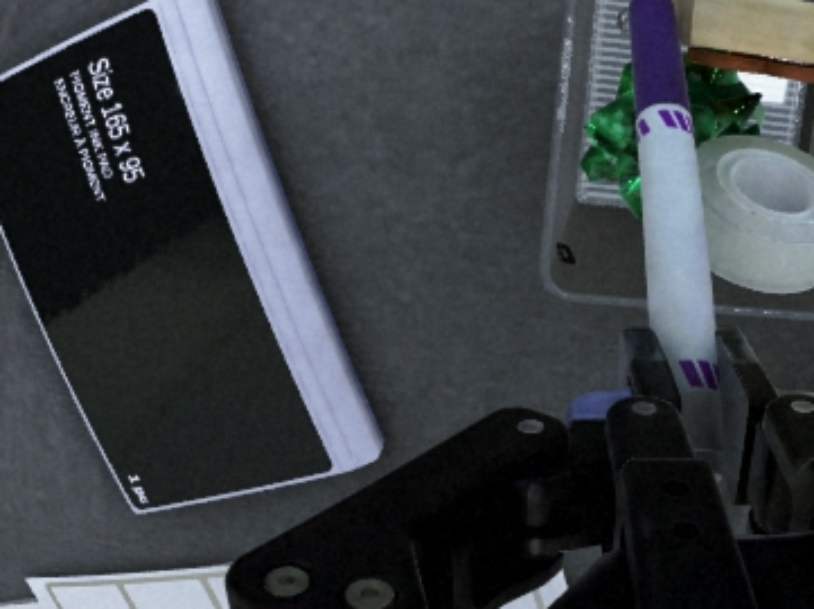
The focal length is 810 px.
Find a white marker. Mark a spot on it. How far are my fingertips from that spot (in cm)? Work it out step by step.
Where the fingertips would meet: at (678, 369), depth ≈ 17.0 cm
White marker: at (668, 292), depth ≈ 16.5 cm
Ahead = object depth − fingertip depth = 16.5 − 17.0 = -0.5 cm
Right of the fingertips ≈ -0.3 cm
Down from the fingertips ≈ -1.7 cm
Total distance = √(ahead² + right² + down²) = √((-0.5)² + (-0.3)² + (-1.7)²) = 1.8 cm
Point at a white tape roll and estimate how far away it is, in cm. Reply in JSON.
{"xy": [774, 199], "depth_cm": 24.9}
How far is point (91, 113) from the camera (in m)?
0.264
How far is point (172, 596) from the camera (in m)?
0.334
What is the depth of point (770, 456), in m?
0.124
